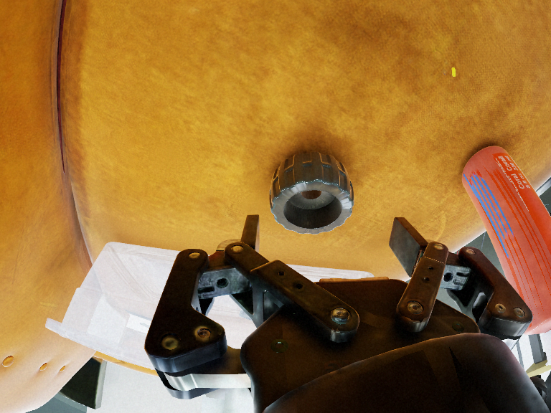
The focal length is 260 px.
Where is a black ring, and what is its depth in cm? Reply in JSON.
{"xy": [309, 183], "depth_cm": 16.0}
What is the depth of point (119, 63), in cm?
13.3
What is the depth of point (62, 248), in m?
0.25
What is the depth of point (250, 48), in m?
0.13
